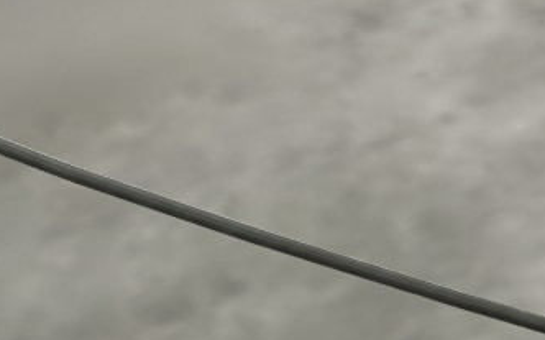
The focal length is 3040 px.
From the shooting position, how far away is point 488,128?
7.134 feet

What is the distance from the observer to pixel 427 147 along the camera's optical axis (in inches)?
85.17

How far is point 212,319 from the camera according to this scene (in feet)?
6.74

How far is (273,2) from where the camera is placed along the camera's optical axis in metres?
2.27

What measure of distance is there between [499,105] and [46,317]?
1.224 ft

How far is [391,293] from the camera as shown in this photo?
206.8 centimetres

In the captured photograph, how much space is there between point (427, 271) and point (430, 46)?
0.730 ft

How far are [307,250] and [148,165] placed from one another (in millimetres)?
1333

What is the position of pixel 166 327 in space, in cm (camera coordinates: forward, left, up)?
(205.1, 7.2, -10.7)

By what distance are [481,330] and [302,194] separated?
0.577 feet

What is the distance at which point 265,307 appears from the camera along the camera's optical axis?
2.06 metres

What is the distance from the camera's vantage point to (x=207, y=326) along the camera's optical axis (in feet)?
6.73

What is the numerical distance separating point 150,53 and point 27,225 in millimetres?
190

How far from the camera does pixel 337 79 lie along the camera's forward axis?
7.260ft

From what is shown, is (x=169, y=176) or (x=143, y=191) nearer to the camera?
(x=143, y=191)

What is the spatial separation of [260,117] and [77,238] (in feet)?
0.56

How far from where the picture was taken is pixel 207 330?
204.8cm

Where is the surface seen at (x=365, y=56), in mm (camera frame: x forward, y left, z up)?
(2229, -68, 83)

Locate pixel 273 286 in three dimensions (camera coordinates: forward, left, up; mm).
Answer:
(2074, -1, -80)
